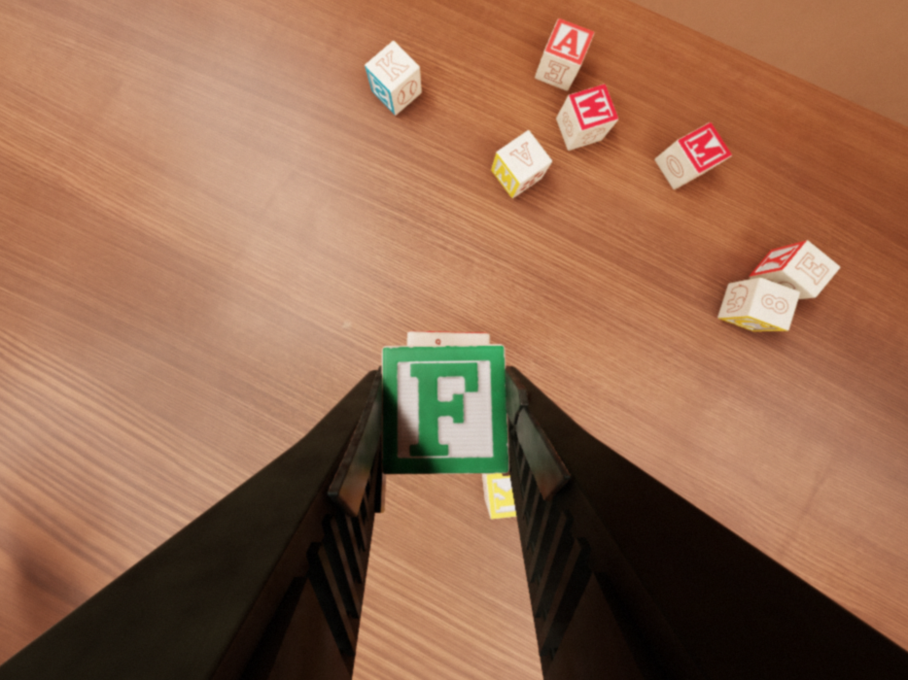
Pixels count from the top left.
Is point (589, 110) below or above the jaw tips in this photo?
above
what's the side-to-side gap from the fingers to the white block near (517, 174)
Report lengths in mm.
57 mm right
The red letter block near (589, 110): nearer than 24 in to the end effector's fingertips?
yes
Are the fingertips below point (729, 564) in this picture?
no
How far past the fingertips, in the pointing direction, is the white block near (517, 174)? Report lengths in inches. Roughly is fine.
8 in
